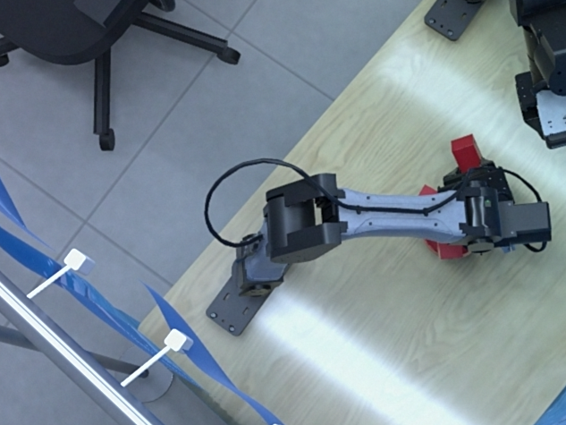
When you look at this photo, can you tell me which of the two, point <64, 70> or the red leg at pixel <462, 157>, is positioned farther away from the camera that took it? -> Point <64, 70>.
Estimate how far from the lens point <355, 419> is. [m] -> 1.66 metres.
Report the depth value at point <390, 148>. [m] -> 1.76 metres.
